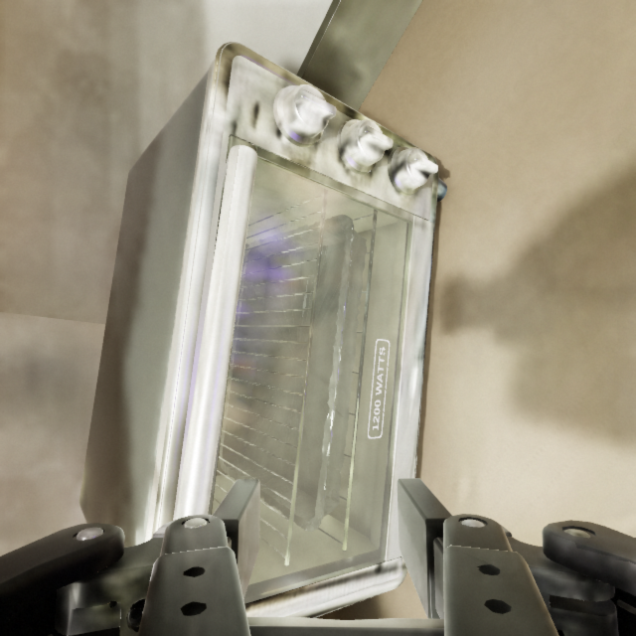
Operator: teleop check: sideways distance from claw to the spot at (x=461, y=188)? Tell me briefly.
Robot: 6.0 in to the right or so.
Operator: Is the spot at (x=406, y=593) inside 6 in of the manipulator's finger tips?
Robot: nope
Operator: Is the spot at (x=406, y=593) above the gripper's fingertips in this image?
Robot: Nope.
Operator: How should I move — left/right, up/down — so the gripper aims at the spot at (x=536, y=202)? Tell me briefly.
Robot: Jog 7.8 in to the right and 7.7 in up.
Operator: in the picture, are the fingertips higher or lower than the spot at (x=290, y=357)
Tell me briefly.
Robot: In the picture, the fingertips appear lower than the spot at (x=290, y=357).
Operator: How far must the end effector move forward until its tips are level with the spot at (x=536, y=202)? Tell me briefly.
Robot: Close to 9.1 in.
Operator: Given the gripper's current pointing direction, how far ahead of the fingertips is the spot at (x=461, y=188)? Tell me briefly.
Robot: 11.6 in forward.
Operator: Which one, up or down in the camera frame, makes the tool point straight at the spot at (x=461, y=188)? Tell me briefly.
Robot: The gripper should go up.
